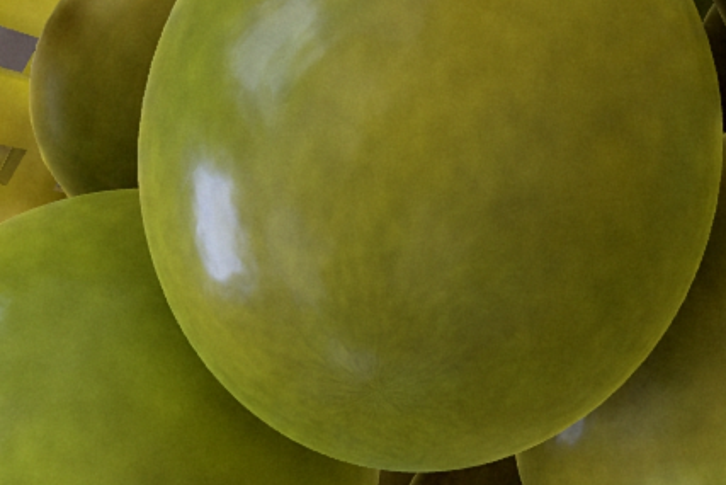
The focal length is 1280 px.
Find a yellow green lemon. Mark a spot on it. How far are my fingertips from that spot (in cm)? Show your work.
Where the fingertips would meet: pixel (416, 374), depth ≈ 7.0 cm
Yellow green lemon: pixel (351, 128), depth ≈ 9.2 cm
Forward = object depth − fingertip depth = 9.2 − 7.0 = 2.2 cm
Right of the fingertips ≈ -0.7 cm
Down from the fingertips ≈ -1.7 cm
Straight-line distance = √(forward² + right² + down²) = √(2.2² + (-0.7)² + (-1.7)²) = 2.9 cm
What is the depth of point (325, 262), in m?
0.092
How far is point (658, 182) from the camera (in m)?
0.103
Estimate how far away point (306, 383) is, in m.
0.097
